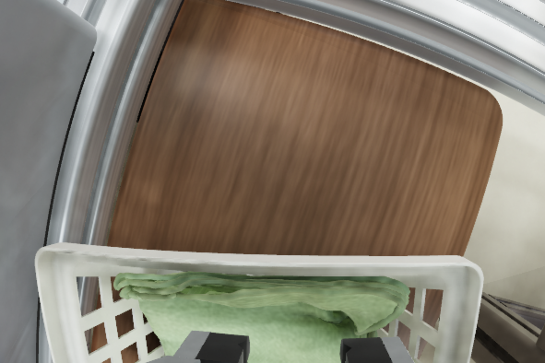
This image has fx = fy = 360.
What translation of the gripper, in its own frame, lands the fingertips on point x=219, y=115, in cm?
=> left 3.6 cm, then up 7.5 cm, then forward 7.4 cm
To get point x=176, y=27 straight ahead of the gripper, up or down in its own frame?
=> up
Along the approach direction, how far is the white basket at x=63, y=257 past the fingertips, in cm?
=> 1.8 cm
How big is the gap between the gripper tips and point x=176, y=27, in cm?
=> 15.4 cm
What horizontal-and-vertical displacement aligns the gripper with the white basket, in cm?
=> left 8.2 cm, then up 2.0 cm
